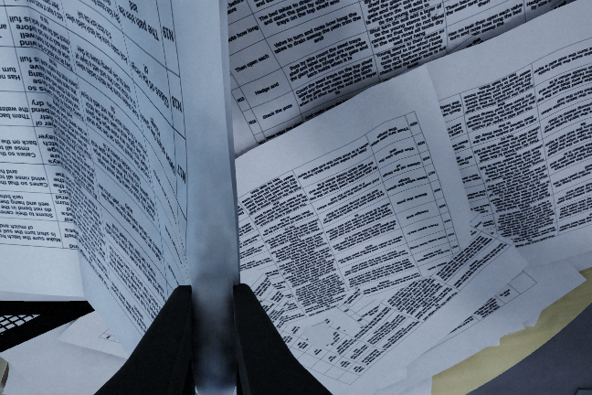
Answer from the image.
[request] Which way to the white printed sheet near (x=343, y=191) from the tool tip, left or right?
(A) left
(B) right
[reply] (B)
[request] Along the gripper's forward direction, how far do the fingertips have left to the white printed sheet near (x=343, y=191)?
(A) 0.364 m
(B) 0.228 m
[reply] (B)
